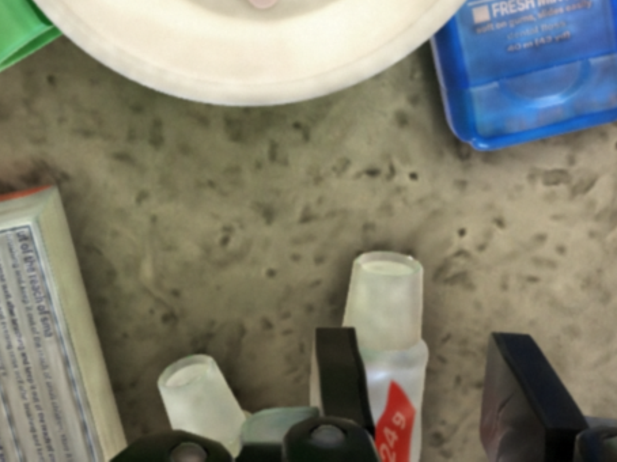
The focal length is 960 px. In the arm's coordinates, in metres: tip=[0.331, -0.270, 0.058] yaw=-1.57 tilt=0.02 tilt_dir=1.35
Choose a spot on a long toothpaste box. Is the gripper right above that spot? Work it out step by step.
Long toothpaste box: pixel (26, 302)
Going straight down, the gripper lands at: (393, 298)
Gap right in the image ≈ -0.080 m
Gap up in the image ≈ -0.002 m
Image right, in the arm's axes = (cos(yaw), sin(yaw)) = (cos(-1.57), sin(-1.57)) = (0.001, -1.000)
Image up, in the arm's axes = (-sin(yaw), cos(yaw)) = (1.000, 0.001)
Move = gap right × image right + gap up × image up = -0.080 × (0.001, -1.000) + (-0.002) × (1.000, 0.001) = (-0.002, 0.080) m
New position = tip + move = (0.331, -0.270) + (-0.002, 0.080) = (0.329, -0.190) m
Distance to move = √((-0.002)² + 0.080²) = 0.080 m
Lined up (within 0.02 m)? 0.080 ≥ 0.02, so no
